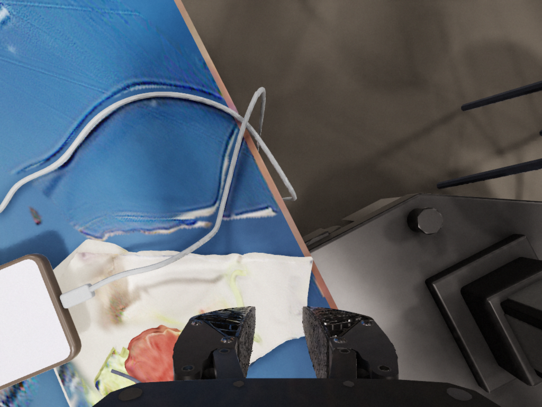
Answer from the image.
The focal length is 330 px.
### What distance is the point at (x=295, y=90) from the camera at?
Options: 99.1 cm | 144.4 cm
99.1 cm

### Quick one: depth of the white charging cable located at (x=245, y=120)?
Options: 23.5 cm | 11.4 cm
23.5 cm

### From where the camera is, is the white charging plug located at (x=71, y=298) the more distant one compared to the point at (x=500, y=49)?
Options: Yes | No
No

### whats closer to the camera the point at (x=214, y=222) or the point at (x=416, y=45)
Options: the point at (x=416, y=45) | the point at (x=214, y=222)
the point at (x=214, y=222)

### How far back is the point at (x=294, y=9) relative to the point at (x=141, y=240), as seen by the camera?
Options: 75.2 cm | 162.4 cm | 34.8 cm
75.2 cm

